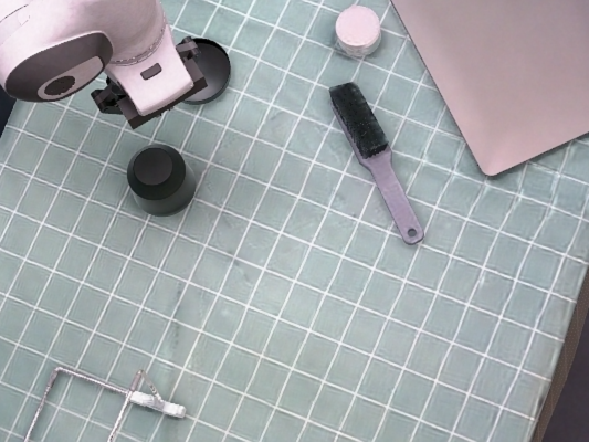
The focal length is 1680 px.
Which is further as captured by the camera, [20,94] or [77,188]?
[77,188]

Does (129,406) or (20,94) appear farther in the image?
(129,406)

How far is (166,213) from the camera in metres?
1.960

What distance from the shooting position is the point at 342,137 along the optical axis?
77.65 inches

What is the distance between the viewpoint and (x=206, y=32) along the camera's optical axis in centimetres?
203.9

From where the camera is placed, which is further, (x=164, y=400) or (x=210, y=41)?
(x=210, y=41)

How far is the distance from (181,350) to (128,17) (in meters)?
0.460

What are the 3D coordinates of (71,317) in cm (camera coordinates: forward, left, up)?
(194.1, 25.9, -11.2)

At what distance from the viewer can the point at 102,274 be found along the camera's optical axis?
1954 mm

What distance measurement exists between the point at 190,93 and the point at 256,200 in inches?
10.22

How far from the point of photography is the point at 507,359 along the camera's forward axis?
1.862m

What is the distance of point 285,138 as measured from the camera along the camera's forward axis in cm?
198.1

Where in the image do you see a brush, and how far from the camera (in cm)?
(376, 150), 194.4 cm

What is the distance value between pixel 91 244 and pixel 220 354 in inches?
8.17

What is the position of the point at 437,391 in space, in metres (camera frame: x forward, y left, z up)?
(1.860, -0.158, -0.189)

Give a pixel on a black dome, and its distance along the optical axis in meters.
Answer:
[150, 174], 1.914 meters

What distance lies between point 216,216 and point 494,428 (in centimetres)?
40.6

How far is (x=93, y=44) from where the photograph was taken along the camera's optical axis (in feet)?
5.260

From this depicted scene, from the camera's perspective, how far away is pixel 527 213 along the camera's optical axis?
1914 mm
